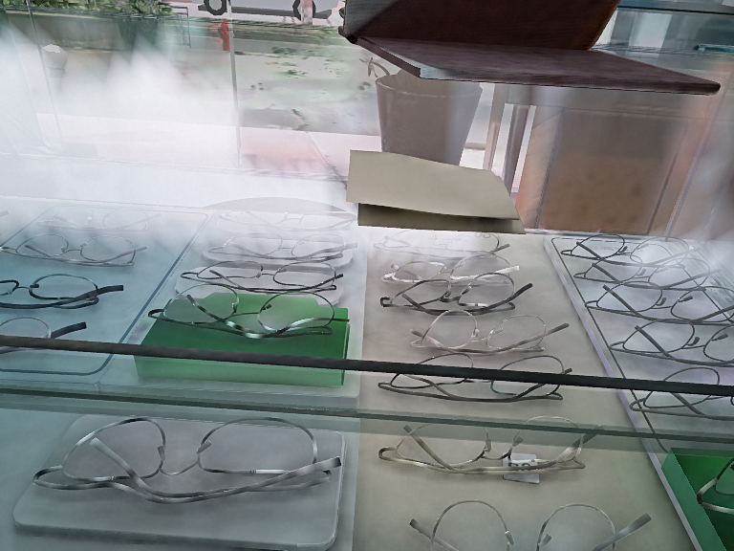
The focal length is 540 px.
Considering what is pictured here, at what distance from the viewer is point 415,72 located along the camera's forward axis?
0.362 meters

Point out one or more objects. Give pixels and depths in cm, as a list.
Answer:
- beige folded sheet (399, 199): 16.8 cm

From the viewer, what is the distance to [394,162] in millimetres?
191

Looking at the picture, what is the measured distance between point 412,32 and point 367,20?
0.039 metres

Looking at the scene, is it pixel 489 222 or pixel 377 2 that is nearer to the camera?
pixel 489 222

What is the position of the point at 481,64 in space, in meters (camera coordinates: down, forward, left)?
(-0.148, 0.376, -0.080)

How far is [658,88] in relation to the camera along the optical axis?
0.365 meters

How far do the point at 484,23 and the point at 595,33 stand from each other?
9.5 centimetres

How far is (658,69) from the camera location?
1.321ft

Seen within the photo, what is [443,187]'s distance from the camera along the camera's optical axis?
177mm

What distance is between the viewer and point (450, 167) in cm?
19.1

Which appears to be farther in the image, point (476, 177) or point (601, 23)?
point (601, 23)

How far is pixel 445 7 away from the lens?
43.1 centimetres

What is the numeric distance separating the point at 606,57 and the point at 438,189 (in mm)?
344

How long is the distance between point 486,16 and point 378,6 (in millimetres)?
89

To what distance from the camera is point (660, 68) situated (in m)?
0.407

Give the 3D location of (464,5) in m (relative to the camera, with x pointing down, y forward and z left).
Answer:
(-0.216, 0.430, -0.078)

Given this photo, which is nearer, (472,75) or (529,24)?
(472,75)
